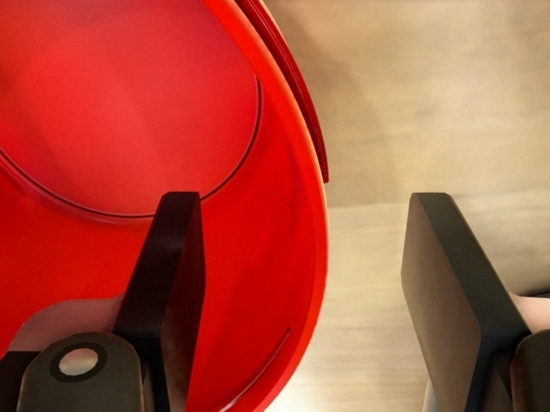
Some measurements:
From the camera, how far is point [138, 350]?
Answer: I'd estimate 2.7 inches.
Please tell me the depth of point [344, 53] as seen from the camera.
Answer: Estimated at 6.3 inches.
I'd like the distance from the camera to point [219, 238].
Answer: Depth: 7.0 inches.
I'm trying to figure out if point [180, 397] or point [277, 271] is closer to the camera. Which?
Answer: Point [180, 397], I think.
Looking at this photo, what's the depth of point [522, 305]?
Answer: About 3.0 inches from the camera.
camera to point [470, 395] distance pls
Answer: About 2.8 inches.
